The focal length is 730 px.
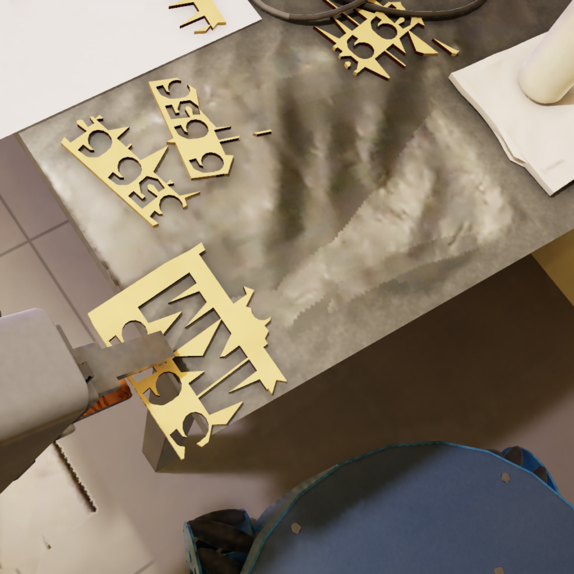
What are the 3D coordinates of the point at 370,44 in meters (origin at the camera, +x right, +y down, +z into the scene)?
(0.057, -0.167, 0.504)

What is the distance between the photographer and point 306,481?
1.021 meters

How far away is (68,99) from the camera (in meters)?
0.443

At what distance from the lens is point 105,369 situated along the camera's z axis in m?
0.338

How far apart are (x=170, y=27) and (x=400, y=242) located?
205mm

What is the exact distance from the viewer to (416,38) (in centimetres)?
51.4

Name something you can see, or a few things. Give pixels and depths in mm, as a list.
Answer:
- long tan spiky strip (205, 7): 486 mm

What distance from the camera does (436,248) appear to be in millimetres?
461

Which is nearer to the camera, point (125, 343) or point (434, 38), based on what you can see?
point (125, 343)

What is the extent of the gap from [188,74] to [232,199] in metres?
0.093

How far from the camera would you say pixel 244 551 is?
0.922 metres

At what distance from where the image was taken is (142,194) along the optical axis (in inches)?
16.88

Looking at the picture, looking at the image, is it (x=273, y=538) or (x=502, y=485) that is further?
(x=502, y=485)

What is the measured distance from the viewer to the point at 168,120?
45.0 centimetres

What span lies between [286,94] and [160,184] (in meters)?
0.108

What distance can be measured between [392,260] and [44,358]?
0.238 meters

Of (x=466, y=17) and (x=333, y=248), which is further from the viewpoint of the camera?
(x=466, y=17)

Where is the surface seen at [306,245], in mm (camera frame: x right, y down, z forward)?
(12, -25, 443)
